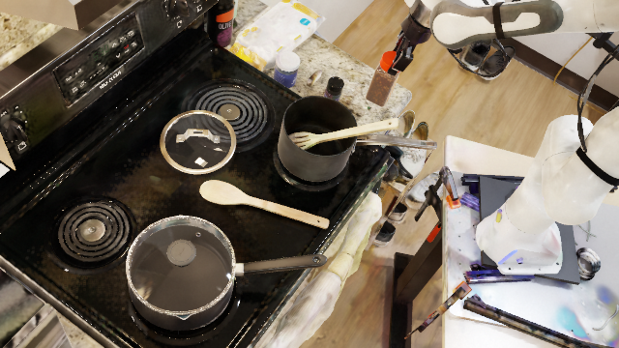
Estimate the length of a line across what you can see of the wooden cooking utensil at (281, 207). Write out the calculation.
Actual size: about 30.2 cm
Endpoints: (200, 187), (328, 219)
Size in the image = sqrt((328 - 200)^2 + (219 - 187)^2) = 132 px
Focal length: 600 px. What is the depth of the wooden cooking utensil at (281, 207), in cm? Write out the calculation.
Depth = focal length * actual size / size in the image = 600 * 30.2 / 132 = 137.3 cm
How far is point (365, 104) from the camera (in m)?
1.67
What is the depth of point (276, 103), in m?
1.55
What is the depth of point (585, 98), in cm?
110.0
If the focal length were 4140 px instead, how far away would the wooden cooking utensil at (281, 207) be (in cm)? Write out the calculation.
Depth = focal length * actual size / size in the image = 4140 * 30.2 / 132 = 947.2 cm
